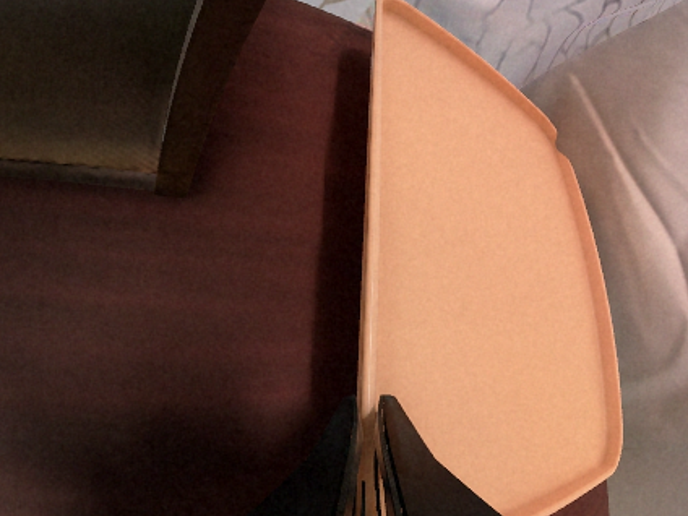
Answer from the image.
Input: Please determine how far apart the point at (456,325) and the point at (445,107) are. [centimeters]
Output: 13 centimeters
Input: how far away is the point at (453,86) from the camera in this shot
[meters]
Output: 0.21 meters
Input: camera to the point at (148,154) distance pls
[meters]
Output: 0.11 meters
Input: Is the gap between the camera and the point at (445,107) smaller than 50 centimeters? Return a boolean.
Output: True
